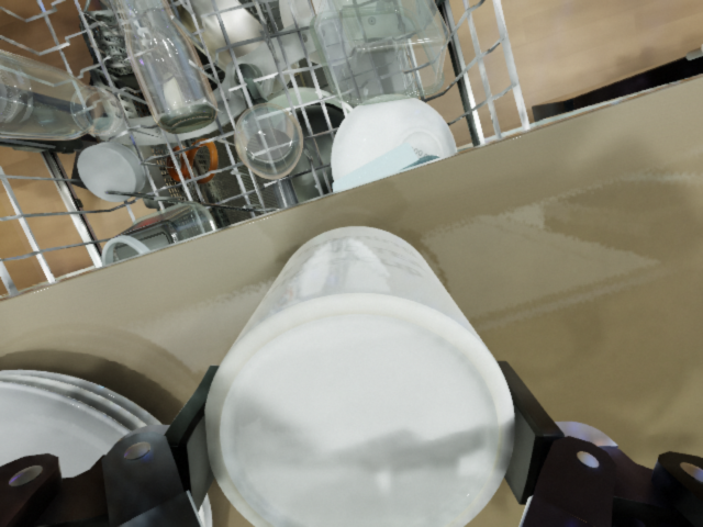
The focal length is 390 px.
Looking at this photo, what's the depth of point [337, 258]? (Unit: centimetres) 12.4 cm
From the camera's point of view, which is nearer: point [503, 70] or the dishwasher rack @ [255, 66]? the dishwasher rack @ [255, 66]
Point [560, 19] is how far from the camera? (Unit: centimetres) 102.4 cm
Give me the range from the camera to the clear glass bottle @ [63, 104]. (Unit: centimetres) 38.2 cm
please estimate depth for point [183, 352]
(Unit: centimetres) 23.6 cm
